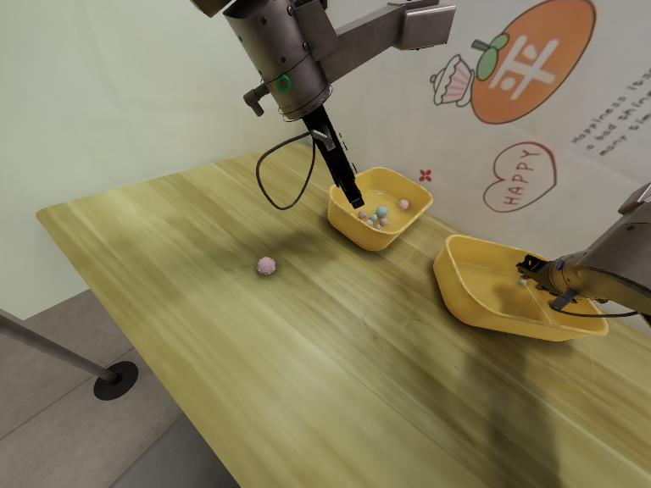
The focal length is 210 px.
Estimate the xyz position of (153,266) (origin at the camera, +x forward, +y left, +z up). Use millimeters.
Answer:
(306, 246, -32)

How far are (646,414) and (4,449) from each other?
1465 mm

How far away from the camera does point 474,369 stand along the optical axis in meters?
0.306

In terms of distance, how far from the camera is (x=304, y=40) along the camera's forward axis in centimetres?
18.3

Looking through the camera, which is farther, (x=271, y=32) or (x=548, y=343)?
(x=548, y=343)

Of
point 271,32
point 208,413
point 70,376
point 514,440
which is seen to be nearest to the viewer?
point 271,32

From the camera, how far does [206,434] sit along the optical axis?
20.5cm

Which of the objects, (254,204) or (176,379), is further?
(254,204)

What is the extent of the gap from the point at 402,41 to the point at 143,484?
88.2 centimetres

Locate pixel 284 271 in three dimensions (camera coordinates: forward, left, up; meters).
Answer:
(0.349, 0.067, -0.045)

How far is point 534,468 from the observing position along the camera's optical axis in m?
0.242

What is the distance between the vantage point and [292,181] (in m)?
0.535

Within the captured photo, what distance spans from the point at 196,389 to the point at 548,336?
1.675ft

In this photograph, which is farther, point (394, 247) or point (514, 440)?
point (394, 247)

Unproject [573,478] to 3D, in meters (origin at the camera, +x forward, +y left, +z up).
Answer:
(0.244, -0.282, -0.266)

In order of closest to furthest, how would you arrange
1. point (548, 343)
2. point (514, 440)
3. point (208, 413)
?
1. point (208, 413)
2. point (514, 440)
3. point (548, 343)

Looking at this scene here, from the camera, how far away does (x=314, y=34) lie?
18.1cm

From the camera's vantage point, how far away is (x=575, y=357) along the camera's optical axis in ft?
1.174

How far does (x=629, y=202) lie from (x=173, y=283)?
604 millimetres

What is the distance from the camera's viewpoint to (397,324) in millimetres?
328

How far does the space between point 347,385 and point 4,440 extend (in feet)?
3.637

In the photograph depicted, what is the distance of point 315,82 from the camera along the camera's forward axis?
20.3 cm

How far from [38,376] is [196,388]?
3.366ft
